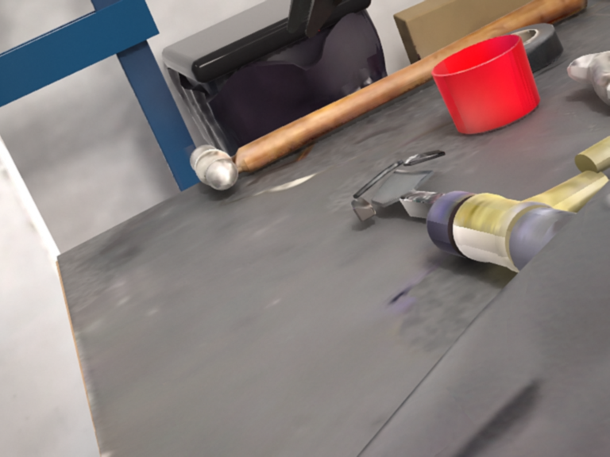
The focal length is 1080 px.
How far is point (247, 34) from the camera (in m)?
2.42
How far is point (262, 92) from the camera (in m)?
2.44
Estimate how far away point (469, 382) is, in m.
0.33
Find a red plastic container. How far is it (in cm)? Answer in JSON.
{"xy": [474, 101], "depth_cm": 66.0}
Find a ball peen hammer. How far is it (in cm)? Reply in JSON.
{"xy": [398, 85], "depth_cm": 81.4}
